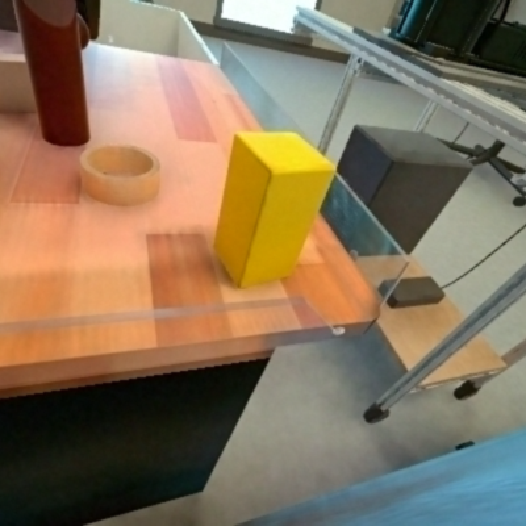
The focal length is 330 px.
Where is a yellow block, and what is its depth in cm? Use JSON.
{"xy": [276, 207], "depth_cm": 12.1}
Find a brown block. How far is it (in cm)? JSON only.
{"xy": [69, 124], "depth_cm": 19.3}
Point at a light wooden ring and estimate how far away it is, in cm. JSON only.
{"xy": [145, 188], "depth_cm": 17.2}
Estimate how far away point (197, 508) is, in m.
0.526
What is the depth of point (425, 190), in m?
0.704
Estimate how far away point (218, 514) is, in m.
0.526
